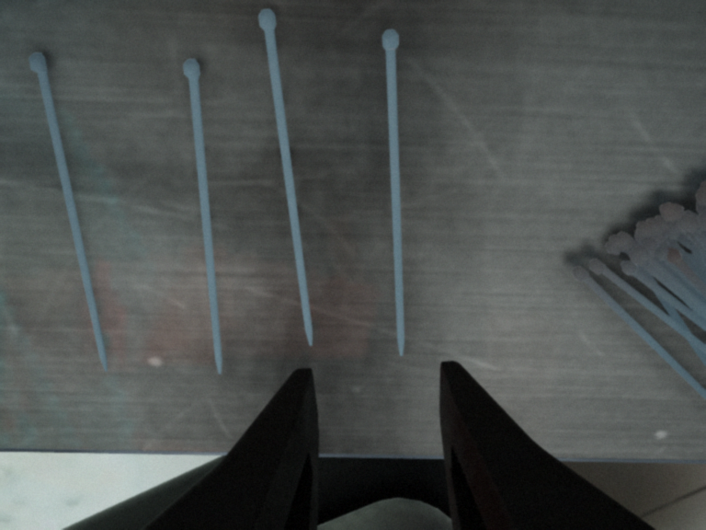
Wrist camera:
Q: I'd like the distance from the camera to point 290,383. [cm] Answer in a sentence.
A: From the lens, point 290,383 is about 10.3 cm away.
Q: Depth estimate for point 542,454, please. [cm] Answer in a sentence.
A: Seen from the camera, point 542,454 lies at a depth of 7.4 cm.
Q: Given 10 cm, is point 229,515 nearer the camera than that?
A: Yes.
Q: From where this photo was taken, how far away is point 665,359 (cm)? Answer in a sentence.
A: Point 665,359 lies at roughly 22.9 cm from the camera.
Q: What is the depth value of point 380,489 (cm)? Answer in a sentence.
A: Seen from the camera, point 380,489 lies at a depth of 32.4 cm.
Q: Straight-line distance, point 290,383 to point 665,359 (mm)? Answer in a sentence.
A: The distance of point 290,383 from point 665,359 is about 178 mm.
